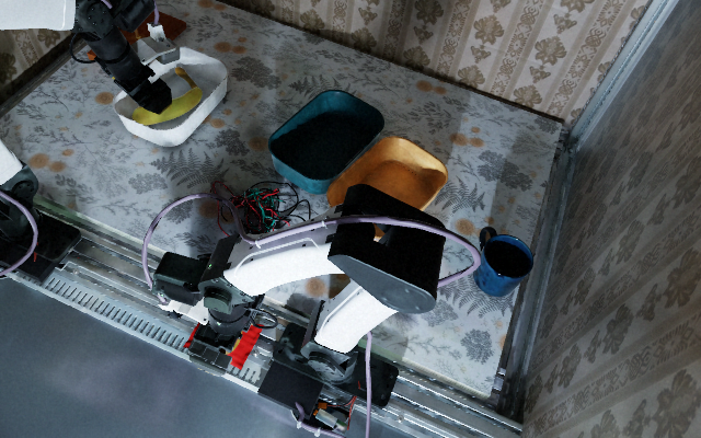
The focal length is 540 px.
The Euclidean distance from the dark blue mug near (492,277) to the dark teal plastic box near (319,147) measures 45.9 centimeters.
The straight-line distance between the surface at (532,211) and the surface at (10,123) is 110.0 centimeters.
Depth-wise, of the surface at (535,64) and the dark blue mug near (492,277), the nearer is the dark blue mug near (492,277).
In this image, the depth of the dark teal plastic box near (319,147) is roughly 116.0 centimeters.
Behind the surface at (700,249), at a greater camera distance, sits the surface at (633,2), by 49.4 centimeters.
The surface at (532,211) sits 112.2 centimeters from the camera.
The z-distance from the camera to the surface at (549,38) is 115.9 centimeters.
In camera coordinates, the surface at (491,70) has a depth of 127.3 centimeters.
